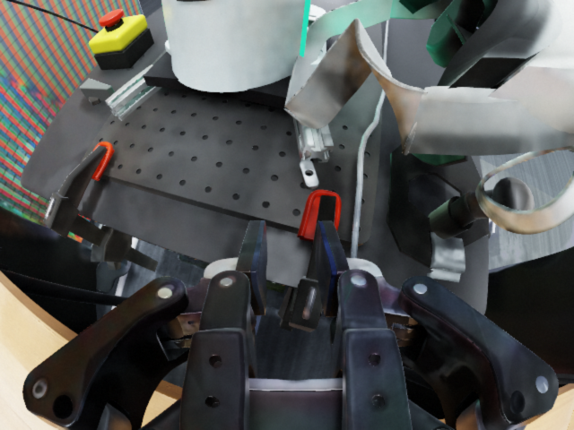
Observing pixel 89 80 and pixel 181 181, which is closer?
pixel 181 181

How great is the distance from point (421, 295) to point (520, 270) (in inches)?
24.67

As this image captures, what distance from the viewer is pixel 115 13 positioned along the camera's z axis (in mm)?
219

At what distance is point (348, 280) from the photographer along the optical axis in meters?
0.071

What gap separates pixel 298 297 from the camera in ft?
0.490

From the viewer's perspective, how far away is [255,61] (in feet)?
0.597

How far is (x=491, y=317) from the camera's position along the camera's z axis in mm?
485

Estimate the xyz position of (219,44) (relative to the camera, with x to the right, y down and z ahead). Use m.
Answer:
(-0.053, -0.133, 0.162)

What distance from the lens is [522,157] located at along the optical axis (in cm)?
10.1

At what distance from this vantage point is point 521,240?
114.3cm

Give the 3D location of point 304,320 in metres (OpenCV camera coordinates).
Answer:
(0.011, 0.064, 0.144)

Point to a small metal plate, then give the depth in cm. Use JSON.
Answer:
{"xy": [308, 168], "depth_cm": 21.1}

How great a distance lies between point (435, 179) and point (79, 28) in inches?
43.24

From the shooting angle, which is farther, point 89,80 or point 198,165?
point 89,80

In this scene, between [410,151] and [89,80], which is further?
[89,80]

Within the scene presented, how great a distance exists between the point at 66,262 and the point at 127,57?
2.665 feet

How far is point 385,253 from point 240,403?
195mm

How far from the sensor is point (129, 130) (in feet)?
0.742
